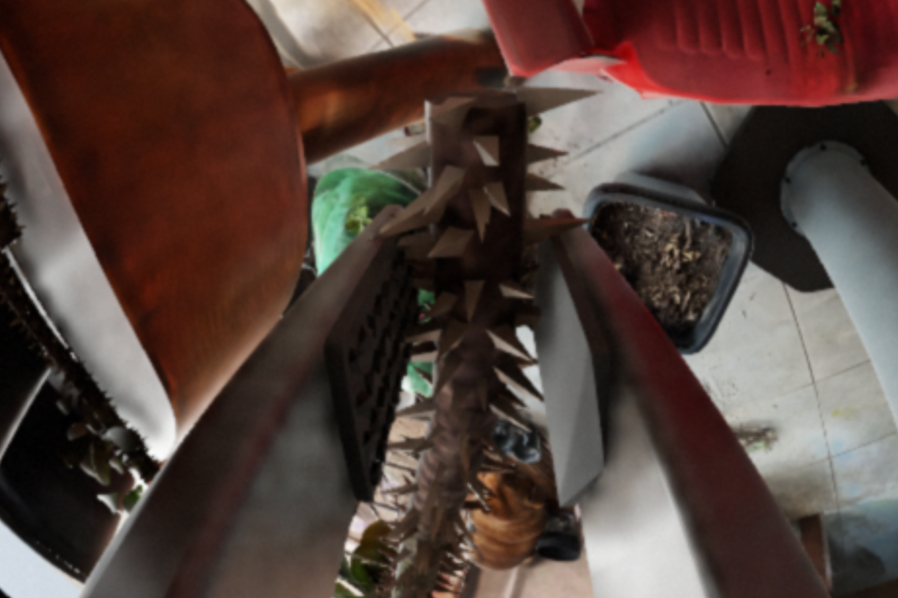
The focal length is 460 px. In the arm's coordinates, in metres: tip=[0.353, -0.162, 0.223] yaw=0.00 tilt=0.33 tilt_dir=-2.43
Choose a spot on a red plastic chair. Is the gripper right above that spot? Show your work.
Red plastic chair: pixel (665, 34)
Where the gripper would land: (584, 61)
Gap right in the image ≈ 0.069 m
Gap up in the image ≈ 0.027 m
Image right, in the arm's axes = (cos(yaw), sin(yaw)) = (cos(0.00), sin(0.00)) = (1.000, 0.000)
Image up, in the arm's axes = (-sin(yaw), cos(yaw)) = (0.000, 1.000)
Move = gap right × image right + gap up × image up = 0.069 × (1.000, 0.000) + 0.027 × (0.000, 1.000) = (0.069, 0.027) m
Target = tip + move = (0.353, -0.162) + (0.069, 0.027) = (0.422, -0.135) m
Distance to move = √(0.069² + 0.027²) = 0.074 m
Lined up (within 0.02 m)? 0.074 ≥ 0.02, so no
